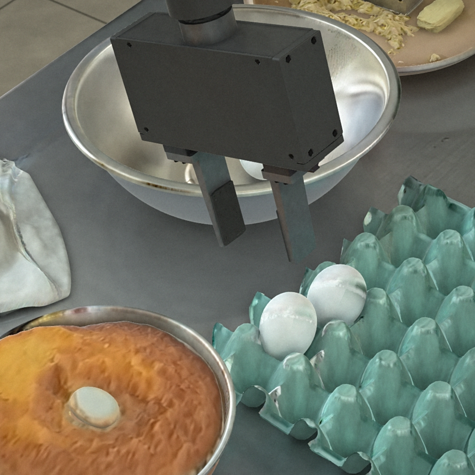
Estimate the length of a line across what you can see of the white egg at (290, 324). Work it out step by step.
True span ≈ 4.4 cm
Opposite edges: (260, 334), (316, 316)
Span in the image = √((316 - 260)² + (334 - 316)²) = 59 px
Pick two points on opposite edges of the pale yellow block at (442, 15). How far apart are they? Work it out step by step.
True span ≈ 2.9 cm
Opposite edges: (432, 3), (449, 24)
Span in the image = √((449 - 432)² + (24 - 3)²) = 27 px
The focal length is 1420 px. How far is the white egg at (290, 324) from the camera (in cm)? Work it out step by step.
Depth = focal length · true span / span in the image = 1420 · 4.4 / 59 = 105.9 cm
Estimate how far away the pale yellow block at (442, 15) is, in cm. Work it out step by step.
Depth = focal length · true span / span in the image = 1420 · 2.9 / 27 = 152.5 cm
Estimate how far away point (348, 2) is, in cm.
147.6
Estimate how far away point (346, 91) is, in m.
1.293
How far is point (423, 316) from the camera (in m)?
1.128
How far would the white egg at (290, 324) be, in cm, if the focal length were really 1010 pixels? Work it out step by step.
Depth = focal length · true span / span in the image = 1010 · 4.4 / 59 = 75.3 cm
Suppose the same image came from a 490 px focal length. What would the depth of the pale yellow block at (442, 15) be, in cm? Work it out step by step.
Depth = focal length · true span / span in the image = 490 · 2.9 / 27 = 52.6 cm
